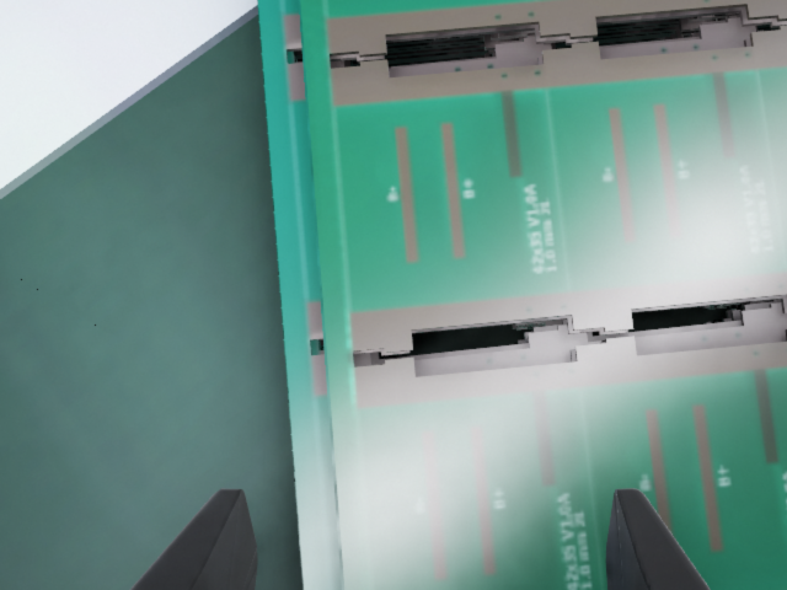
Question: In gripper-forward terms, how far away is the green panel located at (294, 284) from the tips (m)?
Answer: 0.046 m

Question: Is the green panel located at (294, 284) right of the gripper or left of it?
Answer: left

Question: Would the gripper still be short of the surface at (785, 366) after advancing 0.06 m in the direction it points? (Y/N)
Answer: N

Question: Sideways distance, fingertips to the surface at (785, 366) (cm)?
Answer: right: 5.6 cm

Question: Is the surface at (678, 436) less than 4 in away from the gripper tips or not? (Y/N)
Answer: Y

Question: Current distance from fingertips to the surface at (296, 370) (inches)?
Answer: 1.7 in

